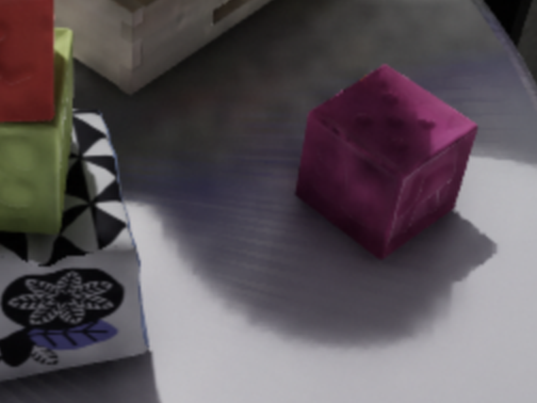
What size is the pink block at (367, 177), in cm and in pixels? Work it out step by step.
True span ≈ 7.3 cm
Endpoints: (333, 223), (430, 94)
Span in the image = √((430 - 333)² + (223 - 94)²) = 161 px
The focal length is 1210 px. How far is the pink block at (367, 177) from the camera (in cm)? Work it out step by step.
Distance = focal length × true span / span in the image = 1210 × 7.3 / 161 = 54.9 cm
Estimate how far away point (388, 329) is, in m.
0.51
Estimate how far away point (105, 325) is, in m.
0.47
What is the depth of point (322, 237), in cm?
55.2
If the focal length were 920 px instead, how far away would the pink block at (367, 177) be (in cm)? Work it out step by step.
Distance = focal length × true span / span in the image = 920 × 7.3 / 161 = 41.7 cm
